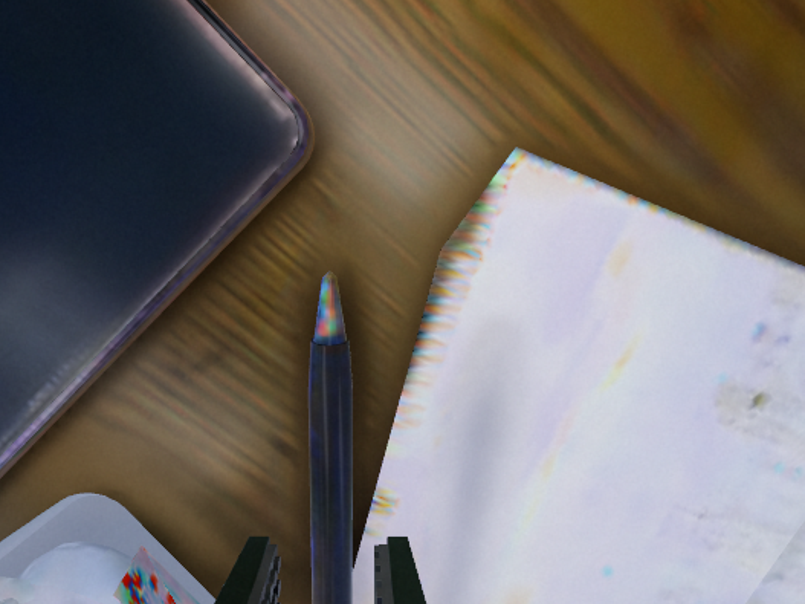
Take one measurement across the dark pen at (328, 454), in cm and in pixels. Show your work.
True size ≈ 1.2 cm
Endpoints: (308, 454), (352, 454)
Size in pixels = 352 − 308 = 44 px
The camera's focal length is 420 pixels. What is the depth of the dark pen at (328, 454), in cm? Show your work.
Distance = focal length × true size ÷ size in pixels = 420 × 1.2 ÷ 44 = 11.5 cm
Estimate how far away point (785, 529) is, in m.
0.127
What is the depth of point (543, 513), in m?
0.126
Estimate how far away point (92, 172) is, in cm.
10.0
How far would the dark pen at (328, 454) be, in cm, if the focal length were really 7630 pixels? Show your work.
Distance = focal length × true size ÷ size in pixels = 7630 × 1.2 ÷ 44 = 208.1 cm
